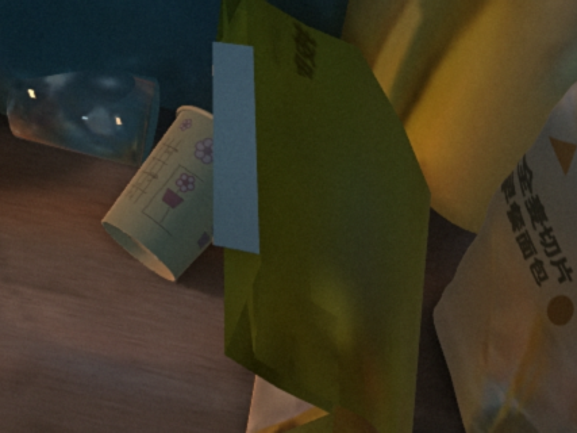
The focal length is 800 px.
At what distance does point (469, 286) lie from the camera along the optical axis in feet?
1.36

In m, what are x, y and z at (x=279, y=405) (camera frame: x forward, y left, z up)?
(0.300, 0.004, -0.070)

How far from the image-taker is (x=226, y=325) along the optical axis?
0.22 metres

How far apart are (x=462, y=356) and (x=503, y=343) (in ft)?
0.20

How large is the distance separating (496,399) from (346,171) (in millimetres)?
182

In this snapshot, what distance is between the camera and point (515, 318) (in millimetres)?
369

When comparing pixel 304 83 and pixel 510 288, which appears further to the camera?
pixel 510 288

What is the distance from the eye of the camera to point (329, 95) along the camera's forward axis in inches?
11.46

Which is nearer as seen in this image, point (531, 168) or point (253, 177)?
point (253, 177)

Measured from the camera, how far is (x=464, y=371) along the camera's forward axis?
0.44 m

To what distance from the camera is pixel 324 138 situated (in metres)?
0.28

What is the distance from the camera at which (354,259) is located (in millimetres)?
273

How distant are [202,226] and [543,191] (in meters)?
0.20

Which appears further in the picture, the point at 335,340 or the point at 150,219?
the point at 150,219

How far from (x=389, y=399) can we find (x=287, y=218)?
0.08m

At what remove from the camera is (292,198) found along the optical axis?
0.26 m

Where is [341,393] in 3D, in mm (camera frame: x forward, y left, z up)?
(247, -16, -54)
